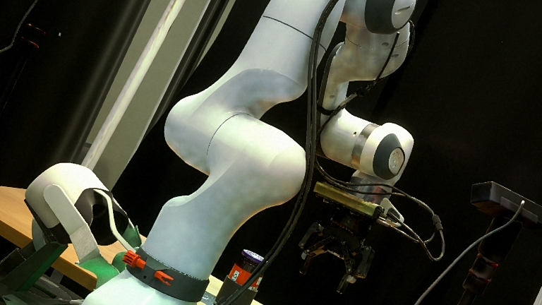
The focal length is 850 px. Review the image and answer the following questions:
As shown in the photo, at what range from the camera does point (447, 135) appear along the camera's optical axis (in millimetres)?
2354

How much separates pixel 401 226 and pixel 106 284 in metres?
1.303

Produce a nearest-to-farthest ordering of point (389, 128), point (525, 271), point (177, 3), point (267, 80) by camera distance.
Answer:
point (267, 80) < point (389, 128) < point (525, 271) < point (177, 3)

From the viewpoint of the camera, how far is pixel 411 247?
2.348 meters

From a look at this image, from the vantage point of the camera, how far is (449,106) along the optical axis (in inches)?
92.97

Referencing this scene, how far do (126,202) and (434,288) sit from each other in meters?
0.946

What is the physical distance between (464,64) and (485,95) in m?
0.105

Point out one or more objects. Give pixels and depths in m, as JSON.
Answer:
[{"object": "white vr headset", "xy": [56, 194], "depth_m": 1.304}]

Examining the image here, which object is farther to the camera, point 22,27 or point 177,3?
point 177,3

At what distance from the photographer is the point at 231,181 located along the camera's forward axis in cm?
119.7

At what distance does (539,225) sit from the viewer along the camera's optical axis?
4.929 ft

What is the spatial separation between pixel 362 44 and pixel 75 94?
1.045 m

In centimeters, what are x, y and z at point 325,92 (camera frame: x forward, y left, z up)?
(158.9, -10.3, 11.2)

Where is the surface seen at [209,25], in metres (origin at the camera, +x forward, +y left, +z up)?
(2.732, 0.197, 0.408)

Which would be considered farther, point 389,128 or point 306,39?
point 389,128

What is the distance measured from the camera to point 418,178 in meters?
2.364

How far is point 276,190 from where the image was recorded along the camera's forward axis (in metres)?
1.186

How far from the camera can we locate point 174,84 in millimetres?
3097
